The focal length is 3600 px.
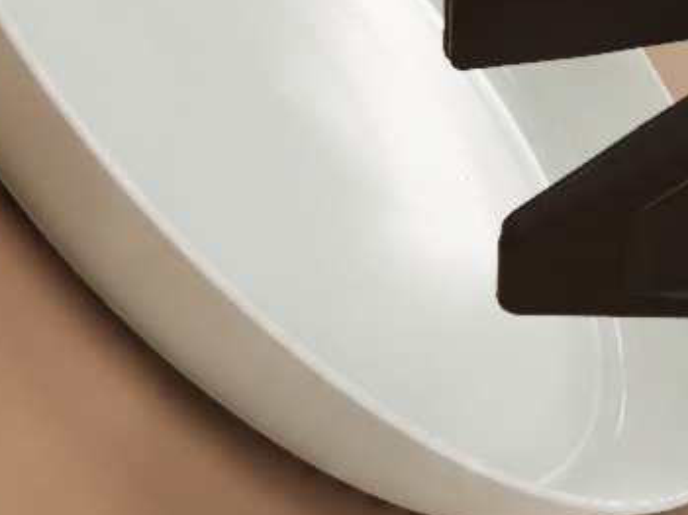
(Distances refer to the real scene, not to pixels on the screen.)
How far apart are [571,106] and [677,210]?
310 millimetres

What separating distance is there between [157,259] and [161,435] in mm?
25

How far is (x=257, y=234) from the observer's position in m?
0.539

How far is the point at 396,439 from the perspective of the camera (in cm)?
49.5

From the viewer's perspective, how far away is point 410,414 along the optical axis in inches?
21.29

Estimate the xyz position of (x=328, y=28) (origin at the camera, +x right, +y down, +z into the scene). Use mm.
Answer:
(-3, -38, 598)

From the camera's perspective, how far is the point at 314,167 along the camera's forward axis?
564mm

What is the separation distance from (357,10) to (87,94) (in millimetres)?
94

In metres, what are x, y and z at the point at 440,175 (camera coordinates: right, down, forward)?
(0.016, -0.014, 0.595)

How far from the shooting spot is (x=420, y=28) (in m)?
0.626

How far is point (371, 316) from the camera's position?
54.9 cm

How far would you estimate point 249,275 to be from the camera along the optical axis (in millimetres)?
531

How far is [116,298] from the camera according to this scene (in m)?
0.494

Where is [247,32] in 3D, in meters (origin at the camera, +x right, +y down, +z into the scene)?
(-0.015, -0.036, 0.575)

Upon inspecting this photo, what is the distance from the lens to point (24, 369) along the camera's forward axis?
0.477 metres

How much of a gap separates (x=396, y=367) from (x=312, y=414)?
5.3 cm
